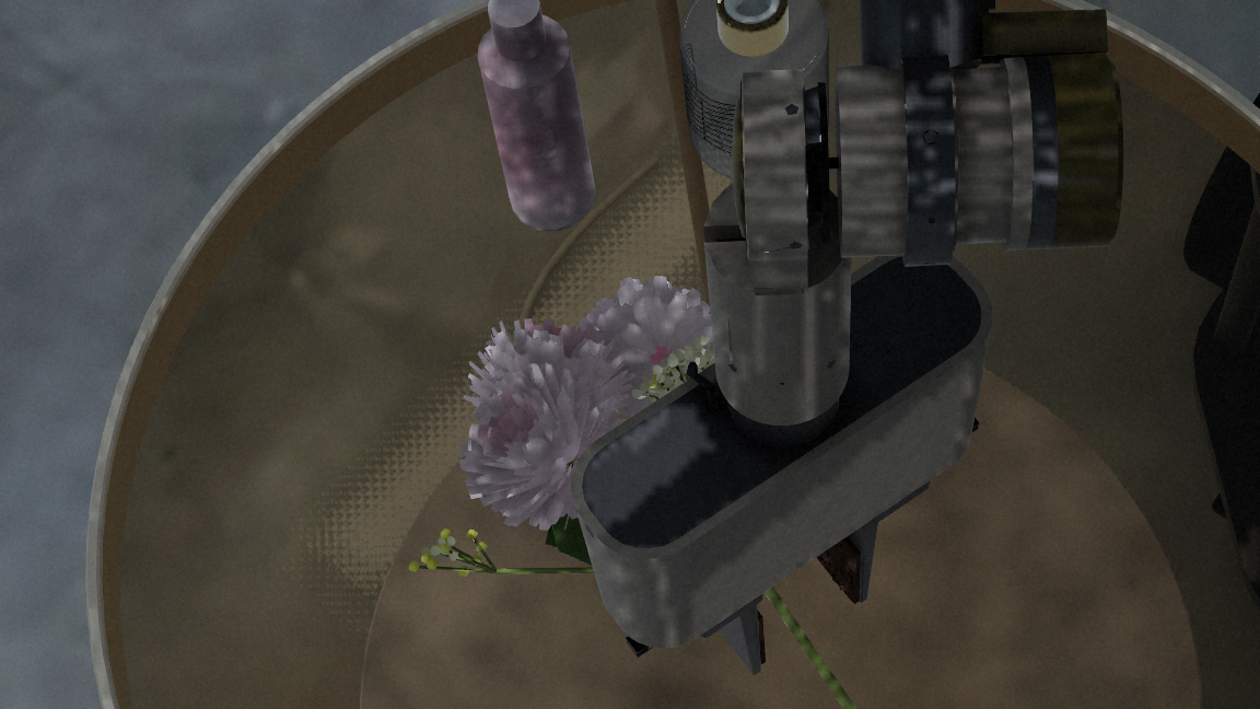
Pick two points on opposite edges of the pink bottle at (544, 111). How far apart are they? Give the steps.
Real size ≈ 4.0 cm
Edges: (492, 121), (580, 105)
Apparent size = √((580 - 492)² + (121 - 105)²) = 89 px
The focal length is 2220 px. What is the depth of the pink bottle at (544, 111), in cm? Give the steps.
Distance = focal length · real size / apparent size = 2220 · 4.0 / 89 = 99.8 cm
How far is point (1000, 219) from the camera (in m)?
0.583
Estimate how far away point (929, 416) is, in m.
0.741
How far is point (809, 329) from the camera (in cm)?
64.3
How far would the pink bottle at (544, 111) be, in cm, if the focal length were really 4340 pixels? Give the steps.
Distance = focal length · real size / apparent size = 4340 · 4.0 / 89 = 195.1 cm
